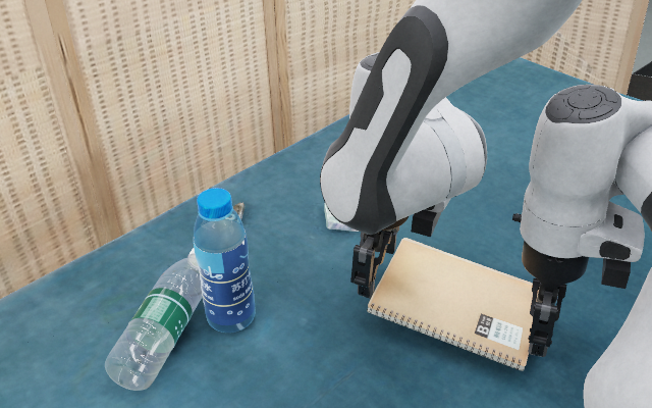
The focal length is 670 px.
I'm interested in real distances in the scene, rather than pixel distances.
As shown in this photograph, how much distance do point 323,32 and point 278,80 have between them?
0.506ft

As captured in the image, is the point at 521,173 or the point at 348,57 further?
the point at 348,57

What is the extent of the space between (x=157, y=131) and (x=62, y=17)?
0.310 meters

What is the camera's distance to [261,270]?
3.299 feet

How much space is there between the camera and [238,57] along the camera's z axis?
1436 mm

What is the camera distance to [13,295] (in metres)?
0.972

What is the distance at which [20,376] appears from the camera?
857mm

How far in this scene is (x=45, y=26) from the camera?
43.43 inches

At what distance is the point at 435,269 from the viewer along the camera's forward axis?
944 mm

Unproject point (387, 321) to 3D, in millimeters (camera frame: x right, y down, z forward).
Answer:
(85, 162, 922)

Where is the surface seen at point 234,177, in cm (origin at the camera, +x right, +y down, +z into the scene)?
(-16.3, -4.6, 119.6)

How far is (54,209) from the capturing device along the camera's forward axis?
128.1 cm

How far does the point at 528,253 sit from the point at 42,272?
97.7 centimetres

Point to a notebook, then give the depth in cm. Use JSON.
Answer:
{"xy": [436, 284], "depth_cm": 92.3}

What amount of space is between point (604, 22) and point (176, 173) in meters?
1.076

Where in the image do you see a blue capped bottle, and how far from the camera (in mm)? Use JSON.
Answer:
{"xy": [211, 245], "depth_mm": 811}

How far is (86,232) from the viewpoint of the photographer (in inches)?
53.10

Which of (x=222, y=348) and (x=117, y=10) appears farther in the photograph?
(x=117, y=10)

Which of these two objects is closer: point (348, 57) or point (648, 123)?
point (648, 123)
